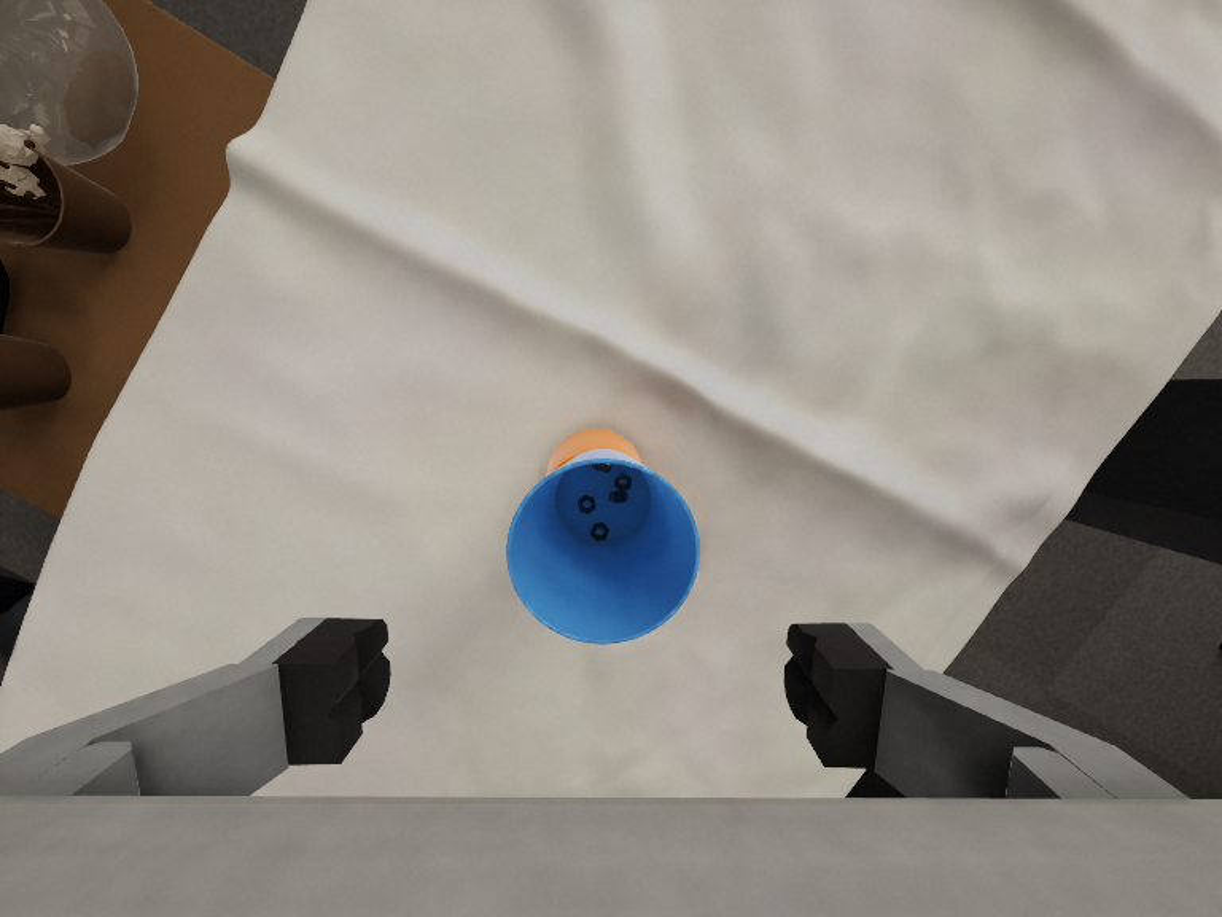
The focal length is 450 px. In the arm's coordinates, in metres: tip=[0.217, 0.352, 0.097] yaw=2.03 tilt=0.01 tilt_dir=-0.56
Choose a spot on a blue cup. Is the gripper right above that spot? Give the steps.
Blue cup: at (618, 572)
Where the gripper would land: (600, 494)
Error right in the picture ≈ 0.009 m
Error up in the picture ≈ -0.028 m
Picture right, in the arm's axes = (cos(yaw), sin(yaw)) = (cos(2.03), sin(2.03)) = (-0.443, 0.896)
Picture up, in the arm's axes = (-sin(yaw), cos(yaw)) = (-0.896, -0.443)
Move = error right · picture right + error up · picture up = 0.009 · (-0.443, 0.896) + (-0.028) · (-0.896, -0.443) = (0.021, 0.020) m
New position = tip + move = (0.217, 0.352) + (0.021, 0.020) = (0.238, 0.372) m
Distance to move = √(0.021² + 0.020²) = 0.029 m
Lined up (within 0.02 m)? 0.029 ≥ 0.02, so no
